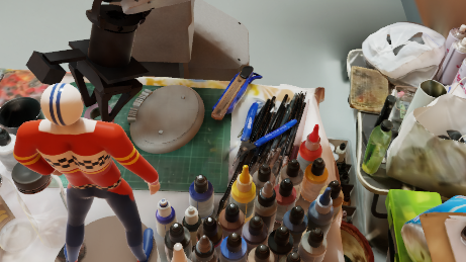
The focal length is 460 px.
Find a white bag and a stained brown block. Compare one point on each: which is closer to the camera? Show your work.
White bag: pixel (459, 143), depth ≈ 110.4 cm
Stained brown block: pixel (371, 83), depth ≈ 151.3 cm
Depths: 110.4 < 151.3
Answer: white bag
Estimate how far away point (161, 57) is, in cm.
114.4
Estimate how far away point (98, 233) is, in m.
0.597
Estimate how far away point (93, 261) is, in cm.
57.1
